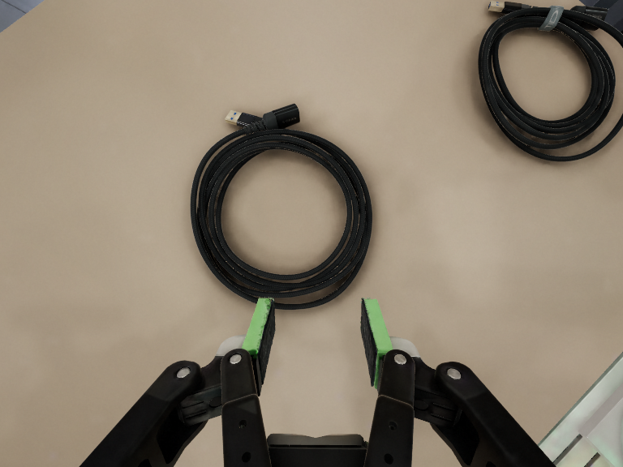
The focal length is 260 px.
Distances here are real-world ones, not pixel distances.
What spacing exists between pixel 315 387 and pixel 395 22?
1.139 ft

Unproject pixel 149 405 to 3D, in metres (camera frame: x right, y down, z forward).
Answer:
(-0.054, 0.058, 0.089)

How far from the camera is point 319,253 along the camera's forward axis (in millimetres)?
232

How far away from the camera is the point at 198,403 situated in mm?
101

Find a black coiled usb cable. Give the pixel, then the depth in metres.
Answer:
[604,85], 0.237 metres

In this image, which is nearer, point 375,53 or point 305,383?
point 305,383

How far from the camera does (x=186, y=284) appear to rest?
23.1 cm

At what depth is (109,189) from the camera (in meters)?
0.243

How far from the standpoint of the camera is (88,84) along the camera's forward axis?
25.6 centimetres

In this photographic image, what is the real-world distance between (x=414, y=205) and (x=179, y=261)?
0.215m

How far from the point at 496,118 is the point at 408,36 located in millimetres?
116

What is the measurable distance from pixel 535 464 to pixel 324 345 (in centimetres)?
16.2

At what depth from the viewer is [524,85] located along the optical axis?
0.807ft

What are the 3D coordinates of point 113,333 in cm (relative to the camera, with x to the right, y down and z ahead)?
(-16.8, 8.6, 22.8)

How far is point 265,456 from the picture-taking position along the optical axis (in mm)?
72

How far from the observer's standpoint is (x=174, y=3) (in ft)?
0.868

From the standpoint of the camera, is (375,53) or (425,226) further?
(375,53)
